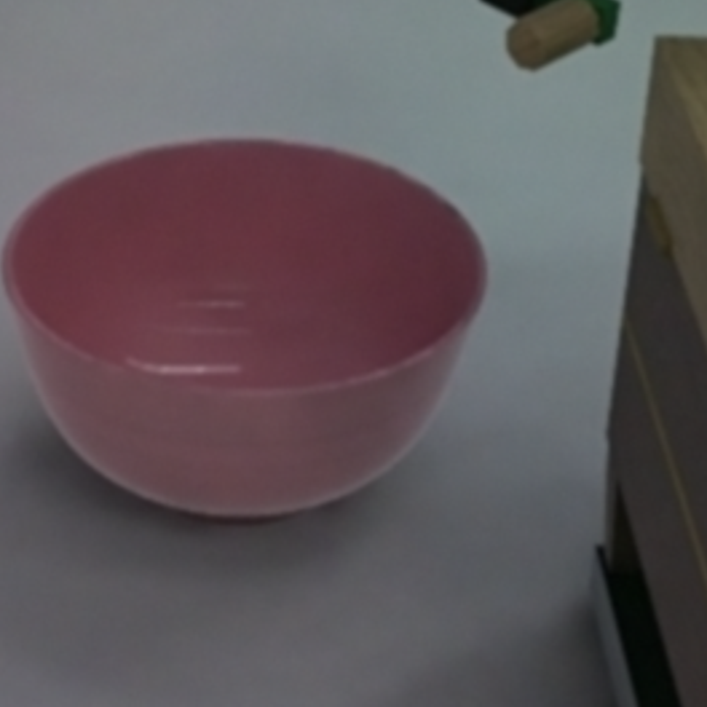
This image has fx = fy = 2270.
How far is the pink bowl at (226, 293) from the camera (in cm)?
71.3
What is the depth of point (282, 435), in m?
0.658
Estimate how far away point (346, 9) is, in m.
1.057
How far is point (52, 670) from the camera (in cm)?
65.5
